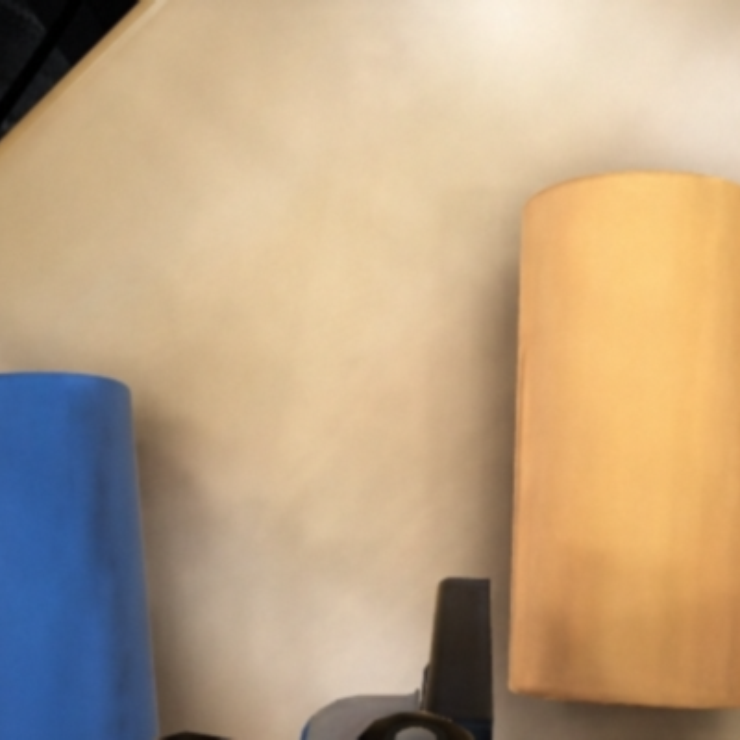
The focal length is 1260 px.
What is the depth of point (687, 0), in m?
0.227
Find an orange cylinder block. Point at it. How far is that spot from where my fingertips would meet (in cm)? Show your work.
Where the fingertips would meet: at (705, 643), depth: about 16.4 cm
Orange cylinder block: at (605, 345), depth: about 17.9 cm
Forward = object depth - fingertip depth = 17.9 - 16.4 = 1.5 cm
Right of the fingertips: about -1.1 cm
Down from the fingertips: about -3.9 cm
Total distance = sqrt(forward^2 + right^2 + down^2) = sqrt(1.5^2 + (-1.1)^2 + (-3.9)^2) = 4.3 cm
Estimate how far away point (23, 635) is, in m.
0.172
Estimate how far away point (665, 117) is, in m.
0.223
